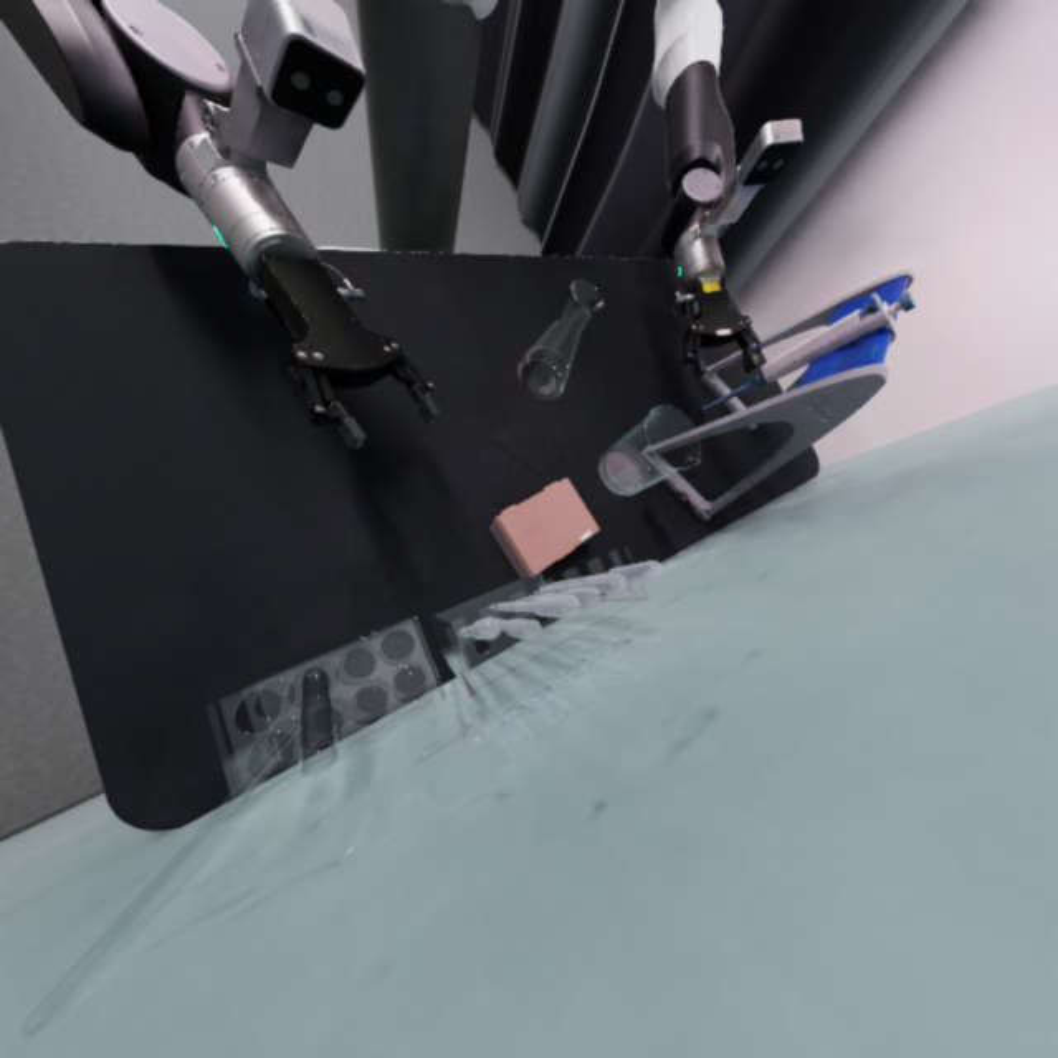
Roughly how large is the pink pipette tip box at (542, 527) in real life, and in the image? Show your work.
Physical size ≈ 12.3 cm
Opposite edges: (504, 552), (583, 502)
Apparent size = √((583 − 504)² + (552 − 502)²) = 93 px
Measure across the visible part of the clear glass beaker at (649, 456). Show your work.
Physical size ≈ 8.2 cm
Opposite edges: (634, 425), (661, 479)
Apparent size = √((661 − 634)² + (479 − 425)²) = 60 px
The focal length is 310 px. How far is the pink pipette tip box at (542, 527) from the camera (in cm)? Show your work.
Distance from the camera = focal length × physical size / apparent size = 310 × 12.3 / 93 = 41.0 cm
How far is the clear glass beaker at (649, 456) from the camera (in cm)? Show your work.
Distance from the camera = focal length × physical size / apparent size = 310 × 8.2 / 60 = 42.4 cm
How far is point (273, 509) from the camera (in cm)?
33.6
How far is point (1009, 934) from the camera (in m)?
0.051
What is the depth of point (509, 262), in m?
0.542
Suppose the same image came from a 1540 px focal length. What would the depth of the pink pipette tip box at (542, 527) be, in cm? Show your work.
Distance from the camera = focal length × physical size / apparent size = 1540 × 12.3 / 93 = 203.7 cm
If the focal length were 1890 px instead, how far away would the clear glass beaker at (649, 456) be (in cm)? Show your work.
Distance from the camera = focal length × physical size / apparent size = 1890 × 8.2 / 60 = 258.3 cm
